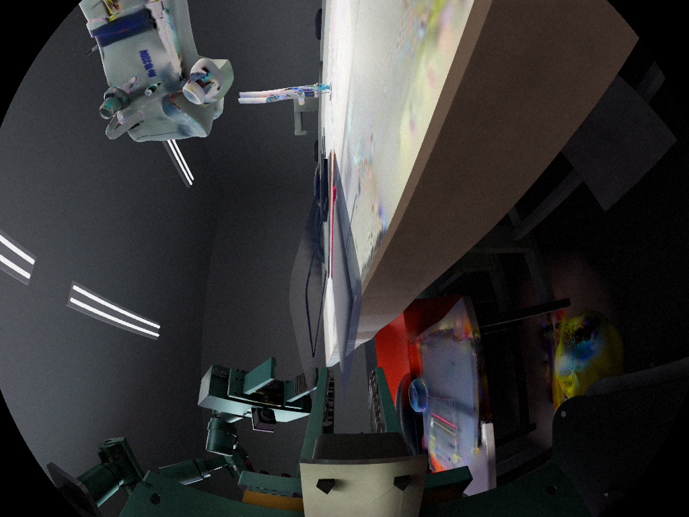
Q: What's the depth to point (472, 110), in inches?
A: 1.5 inches
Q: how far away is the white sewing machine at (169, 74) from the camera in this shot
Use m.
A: 0.142 meters
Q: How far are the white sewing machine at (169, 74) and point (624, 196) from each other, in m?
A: 0.933 meters
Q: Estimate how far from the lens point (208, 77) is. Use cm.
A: 15.5 centimeters
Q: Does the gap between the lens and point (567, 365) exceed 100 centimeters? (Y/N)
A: N
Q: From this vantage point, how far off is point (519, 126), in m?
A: 0.040 meters
